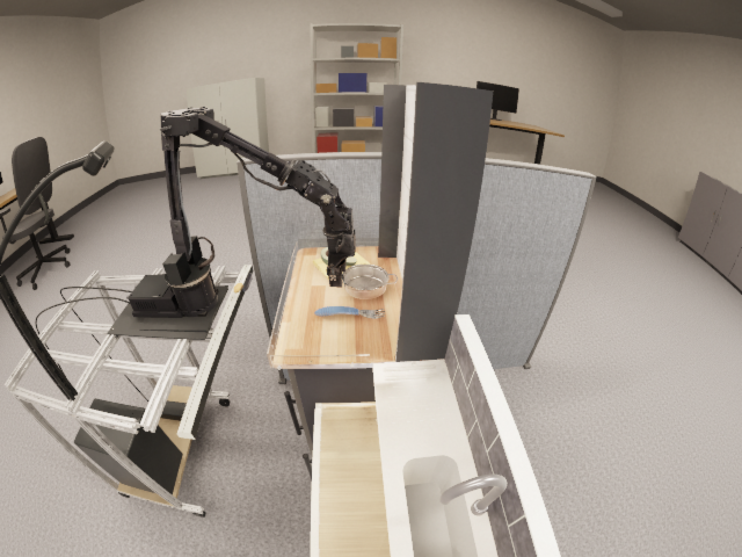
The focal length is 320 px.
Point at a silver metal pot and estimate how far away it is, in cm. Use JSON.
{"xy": [361, 281], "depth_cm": 70.7}
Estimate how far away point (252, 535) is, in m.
0.679
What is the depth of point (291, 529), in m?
0.712
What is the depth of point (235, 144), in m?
0.443
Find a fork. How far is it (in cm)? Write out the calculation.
Location: (346, 309)
Edges: (316, 310), (384, 313)
Size in the image = √((384 - 316)² + (313 - 310)²) = 68 px
True size ≈ 13.0 cm
Distance from the camera = focal length × true size / size in the image = 320 × 13.0 / 68 = 61.2 cm
